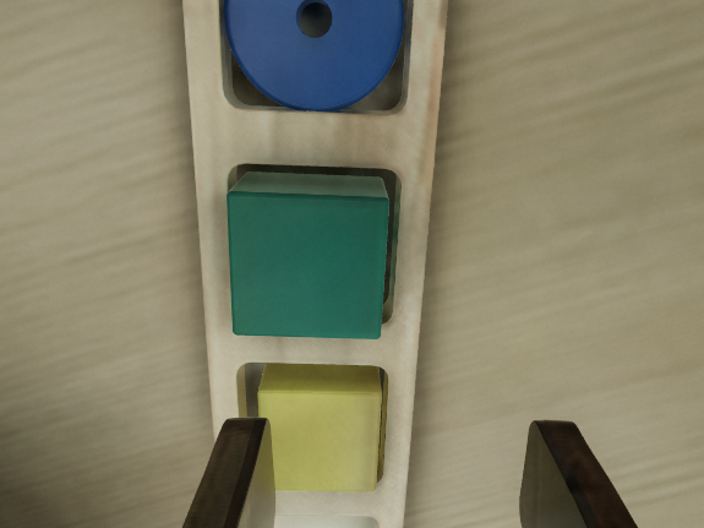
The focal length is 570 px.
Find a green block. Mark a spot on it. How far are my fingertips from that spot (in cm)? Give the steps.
Where the fingertips would meet: at (396, 454), depth ≈ 10.1 cm
Green block: at (287, 288), depth ≈ 12.4 cm
Forward = object depth − fingertip depth = 12.4 − 10.1 = 2.3 cm
Right of the fingertips ≈ -2.3 cm
Down from the fingertips ≈ -3.0 cm
Total distance = √(forward² + right² + down²) = √(2.3² + (-2.3)² + (-3.0)²) = 4.4 cm
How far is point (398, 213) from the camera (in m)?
0.133
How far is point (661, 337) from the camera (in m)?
0.162
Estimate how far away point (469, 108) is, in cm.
13.7
